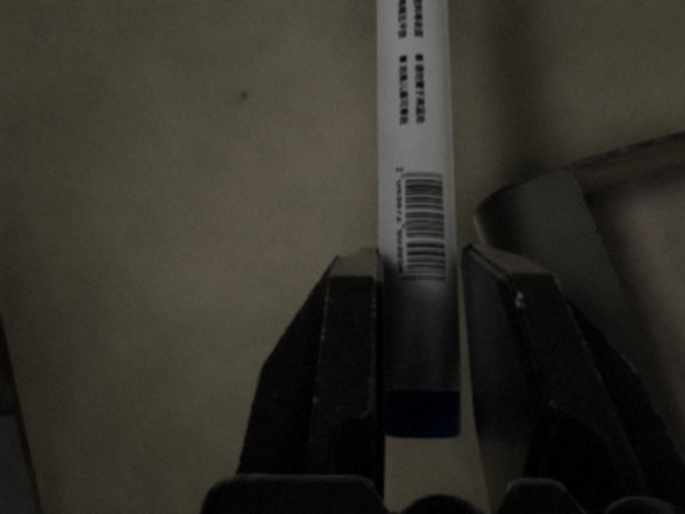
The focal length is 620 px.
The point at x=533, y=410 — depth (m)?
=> 0.062 m
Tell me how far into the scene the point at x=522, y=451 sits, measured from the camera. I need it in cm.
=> 6.6 cm
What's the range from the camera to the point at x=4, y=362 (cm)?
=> 16.1 cm
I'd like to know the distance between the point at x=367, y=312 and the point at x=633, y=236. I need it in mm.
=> 107 mm
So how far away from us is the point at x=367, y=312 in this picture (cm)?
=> 7.4 cm
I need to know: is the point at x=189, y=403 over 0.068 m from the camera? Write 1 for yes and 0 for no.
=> 1
